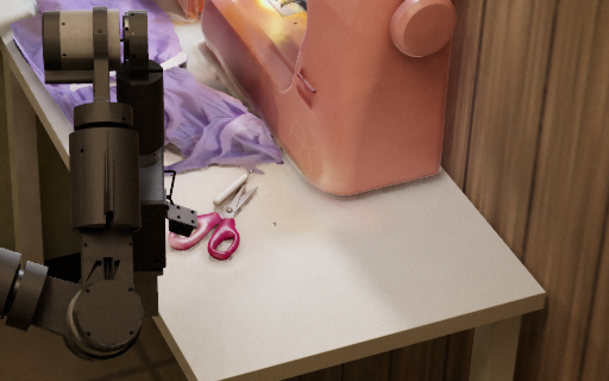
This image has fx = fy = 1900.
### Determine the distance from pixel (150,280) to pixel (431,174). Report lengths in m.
0.51

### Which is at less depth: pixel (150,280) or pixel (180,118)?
pixel (150,280)

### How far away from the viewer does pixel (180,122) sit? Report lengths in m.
2.40

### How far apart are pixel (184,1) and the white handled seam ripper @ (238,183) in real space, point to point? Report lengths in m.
0.42

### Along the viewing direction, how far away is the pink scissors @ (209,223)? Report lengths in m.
2.25

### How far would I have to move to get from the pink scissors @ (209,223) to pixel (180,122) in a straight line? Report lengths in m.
0.20

